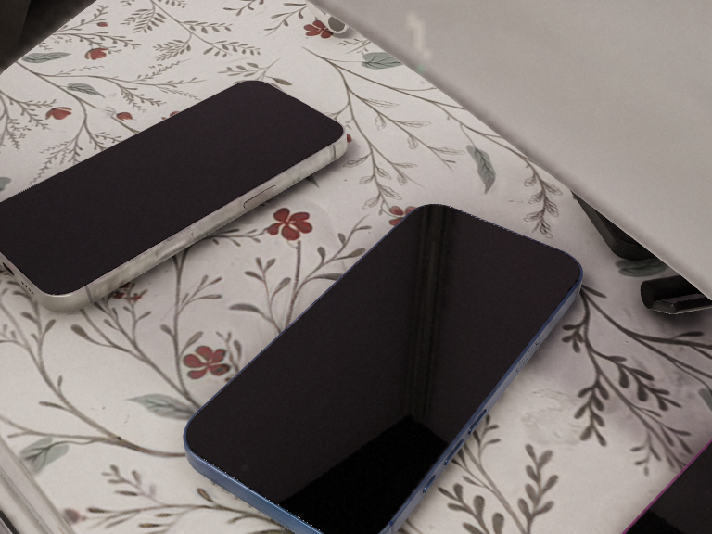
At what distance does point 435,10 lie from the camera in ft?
0.446

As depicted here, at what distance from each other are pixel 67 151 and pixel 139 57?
8.6 centimetres

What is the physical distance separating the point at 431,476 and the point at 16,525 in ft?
0.455

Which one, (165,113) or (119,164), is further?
(165,113)

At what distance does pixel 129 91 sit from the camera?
45.7 centimetres

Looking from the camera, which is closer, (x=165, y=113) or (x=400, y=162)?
(x=400, y=162)

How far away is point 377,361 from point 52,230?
0.143m

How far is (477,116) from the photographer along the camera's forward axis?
14.8 cm

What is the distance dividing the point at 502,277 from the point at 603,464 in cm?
7.9

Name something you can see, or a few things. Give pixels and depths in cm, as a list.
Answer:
- blue phone (321, 454): 27.6 cm

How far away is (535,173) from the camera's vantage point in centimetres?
39.5

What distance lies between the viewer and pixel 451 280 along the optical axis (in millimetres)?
334

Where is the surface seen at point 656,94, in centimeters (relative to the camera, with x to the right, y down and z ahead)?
(4.2, -2.4, 13.1)

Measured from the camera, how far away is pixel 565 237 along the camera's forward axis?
0.363 metres

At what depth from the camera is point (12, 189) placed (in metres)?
0.400

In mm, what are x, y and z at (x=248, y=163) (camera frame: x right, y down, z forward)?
(-44, -42, 388)

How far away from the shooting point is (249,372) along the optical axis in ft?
0.988

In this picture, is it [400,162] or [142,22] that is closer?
[400,162]
